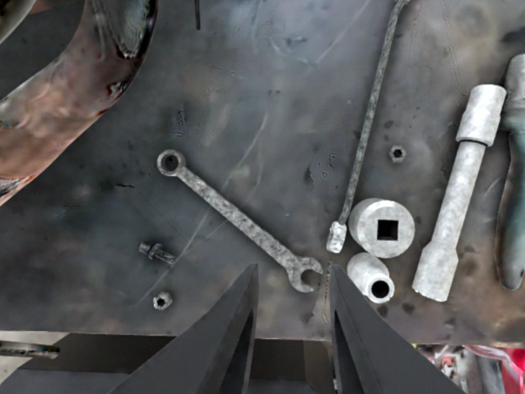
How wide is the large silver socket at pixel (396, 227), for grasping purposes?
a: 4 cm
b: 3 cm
a
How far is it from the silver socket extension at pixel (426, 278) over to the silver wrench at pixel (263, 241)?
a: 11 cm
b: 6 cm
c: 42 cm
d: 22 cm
a
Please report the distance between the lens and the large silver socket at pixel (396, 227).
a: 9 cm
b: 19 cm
b
